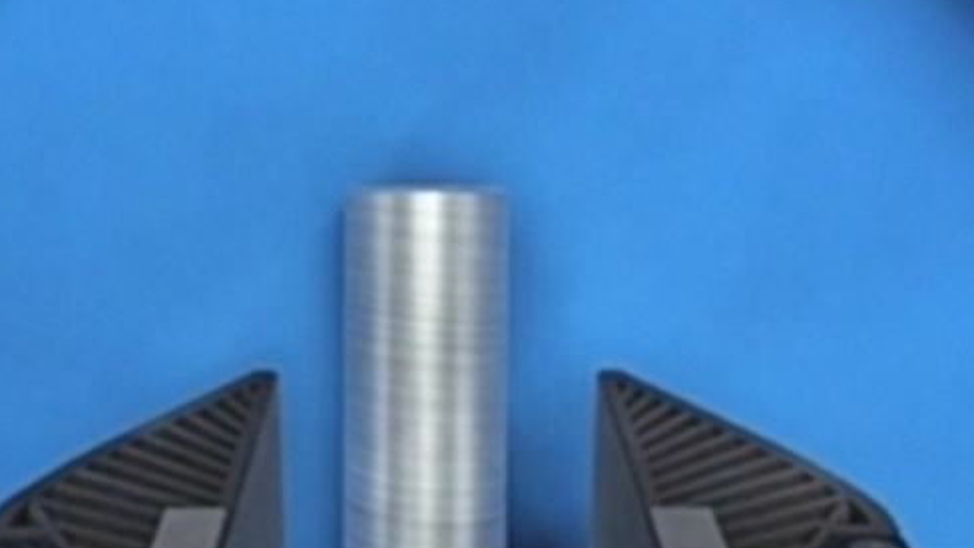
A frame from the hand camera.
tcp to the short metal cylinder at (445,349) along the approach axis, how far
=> About 0.5 inches, forward only.
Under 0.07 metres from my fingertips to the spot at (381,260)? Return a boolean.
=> true
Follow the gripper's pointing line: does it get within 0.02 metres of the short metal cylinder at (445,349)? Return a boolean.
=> true
